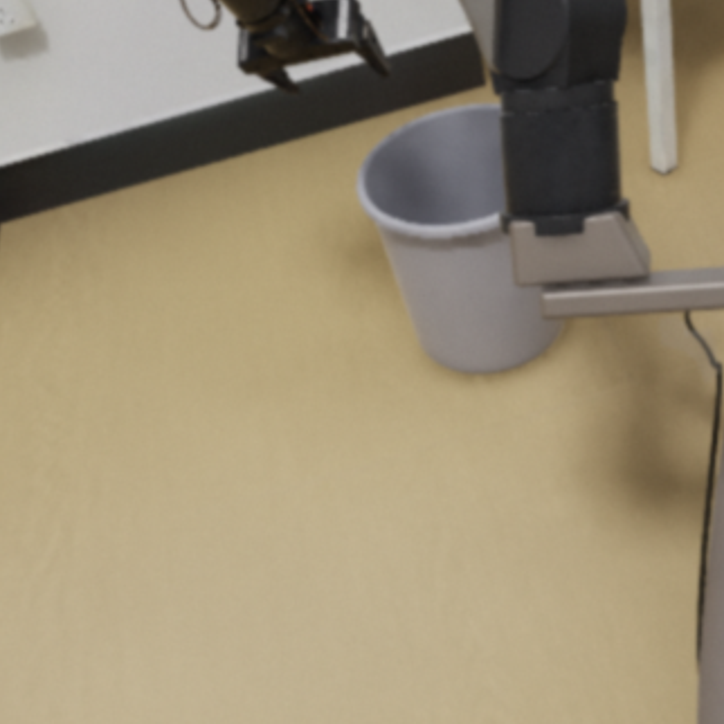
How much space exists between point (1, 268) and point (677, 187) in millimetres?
1006

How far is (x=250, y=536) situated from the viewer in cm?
116.9

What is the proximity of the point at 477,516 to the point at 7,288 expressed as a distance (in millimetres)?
870

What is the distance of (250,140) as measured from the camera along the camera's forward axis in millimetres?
1727

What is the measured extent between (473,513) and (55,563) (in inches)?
18.88

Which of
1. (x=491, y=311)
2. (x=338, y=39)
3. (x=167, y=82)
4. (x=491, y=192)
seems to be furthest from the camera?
(x=167, y=82)

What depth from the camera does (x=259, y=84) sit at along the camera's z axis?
1681 millimetres

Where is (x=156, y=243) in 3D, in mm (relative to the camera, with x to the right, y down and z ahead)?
(-306, -174, 1619)

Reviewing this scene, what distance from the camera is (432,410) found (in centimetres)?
124.0

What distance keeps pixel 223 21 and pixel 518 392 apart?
29.79 inches

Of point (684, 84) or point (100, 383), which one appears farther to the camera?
point (684, 84)

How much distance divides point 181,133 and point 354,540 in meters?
0.836

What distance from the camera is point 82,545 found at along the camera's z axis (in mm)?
1219

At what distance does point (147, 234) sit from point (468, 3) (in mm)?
1007

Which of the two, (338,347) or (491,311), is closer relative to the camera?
(491,311)

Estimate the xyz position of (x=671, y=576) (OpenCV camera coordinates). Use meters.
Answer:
(0.298, 0.207, 1.007)

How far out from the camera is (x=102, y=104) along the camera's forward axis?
1668 mm

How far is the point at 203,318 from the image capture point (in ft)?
4.806

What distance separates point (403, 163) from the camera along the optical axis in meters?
1.255

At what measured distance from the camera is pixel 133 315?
1.505 metres

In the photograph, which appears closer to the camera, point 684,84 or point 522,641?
point 522,641

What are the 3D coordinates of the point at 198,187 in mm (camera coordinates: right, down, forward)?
(-254, -270, 1702)

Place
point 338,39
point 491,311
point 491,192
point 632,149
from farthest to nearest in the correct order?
point 632,149 → point 491,192 → point 491,311 → point 338,39
